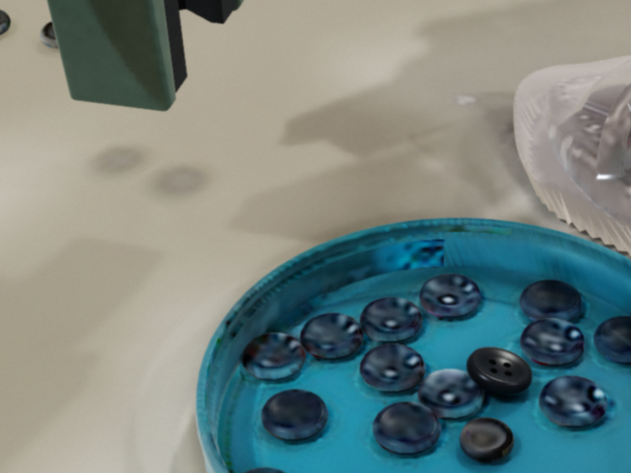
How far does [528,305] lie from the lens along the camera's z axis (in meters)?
0.322

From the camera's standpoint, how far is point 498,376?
303 millimetres

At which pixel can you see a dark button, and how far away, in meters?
[273, 354], 0.314 meters

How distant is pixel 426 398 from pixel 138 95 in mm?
85

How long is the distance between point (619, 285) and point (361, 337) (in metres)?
0.055

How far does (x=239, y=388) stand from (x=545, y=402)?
6.1 centimetres

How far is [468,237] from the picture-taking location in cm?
33.0

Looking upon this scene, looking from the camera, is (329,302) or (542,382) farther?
(329,302)

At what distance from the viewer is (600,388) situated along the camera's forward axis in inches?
11.87

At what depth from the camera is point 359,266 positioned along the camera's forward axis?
0.330 m

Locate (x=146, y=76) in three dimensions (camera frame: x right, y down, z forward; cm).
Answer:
(-3.4, -3.2, 30.7)

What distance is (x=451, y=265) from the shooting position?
33.5 centimetres

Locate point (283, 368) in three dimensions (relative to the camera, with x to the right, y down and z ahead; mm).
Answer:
(-7, 27, 309)

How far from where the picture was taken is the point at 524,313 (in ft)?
1.059

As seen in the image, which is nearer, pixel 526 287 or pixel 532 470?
pixel 532 470

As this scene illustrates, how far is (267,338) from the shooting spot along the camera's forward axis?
1.040 feet

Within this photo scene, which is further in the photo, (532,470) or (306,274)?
(306,274)
